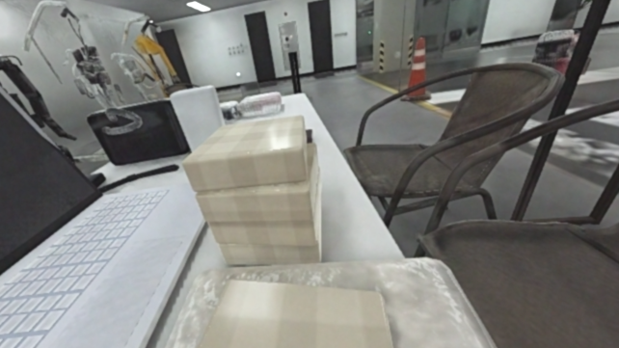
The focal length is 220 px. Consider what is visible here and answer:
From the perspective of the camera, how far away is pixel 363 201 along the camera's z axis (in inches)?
11.94

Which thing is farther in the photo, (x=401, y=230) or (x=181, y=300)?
(x=401, y=230)

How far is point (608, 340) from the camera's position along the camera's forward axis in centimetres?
39.6

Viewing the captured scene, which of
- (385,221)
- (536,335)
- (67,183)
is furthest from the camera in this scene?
(385,221)

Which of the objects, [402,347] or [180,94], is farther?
[180,94]

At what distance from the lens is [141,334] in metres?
0.161

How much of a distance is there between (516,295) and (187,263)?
1.841 feet

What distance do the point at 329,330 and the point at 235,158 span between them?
12.5 centimetres

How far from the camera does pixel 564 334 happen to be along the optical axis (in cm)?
40.2

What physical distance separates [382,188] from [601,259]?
445mm

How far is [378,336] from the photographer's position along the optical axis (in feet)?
0.389

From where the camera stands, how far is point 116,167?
1.687 feet

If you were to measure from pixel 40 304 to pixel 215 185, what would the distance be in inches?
8.17

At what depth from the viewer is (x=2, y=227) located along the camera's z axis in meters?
0.231

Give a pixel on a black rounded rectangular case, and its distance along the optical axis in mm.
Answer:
(138, 129), 475 mm

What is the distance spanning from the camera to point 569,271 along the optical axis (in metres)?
0.500

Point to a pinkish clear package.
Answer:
(245, 109)

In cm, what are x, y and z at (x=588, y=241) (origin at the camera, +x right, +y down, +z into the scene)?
(59.2, 14.5, 56.4)

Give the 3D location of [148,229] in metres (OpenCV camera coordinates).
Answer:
(-0.210, 0.072, 0.268)
